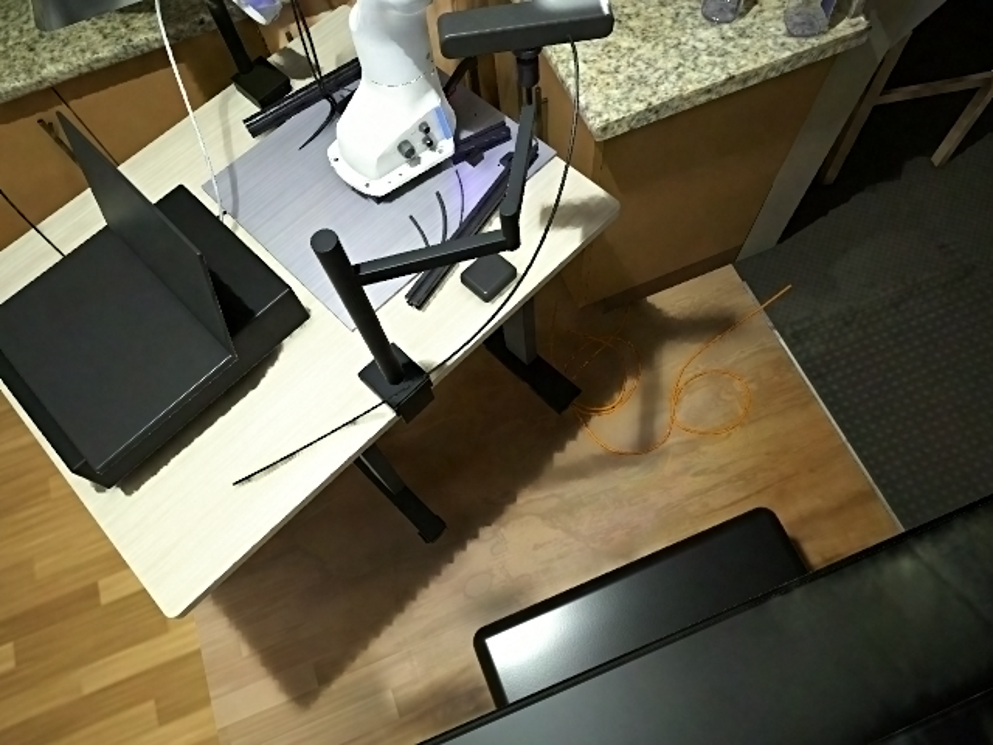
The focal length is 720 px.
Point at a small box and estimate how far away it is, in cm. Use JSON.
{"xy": [480, 272], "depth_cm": 109.7}
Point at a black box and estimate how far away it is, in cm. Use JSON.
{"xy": [95, 353], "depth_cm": 100.3}
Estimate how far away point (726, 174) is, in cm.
153.6
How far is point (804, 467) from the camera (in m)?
1.766
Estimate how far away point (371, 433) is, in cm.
103.4
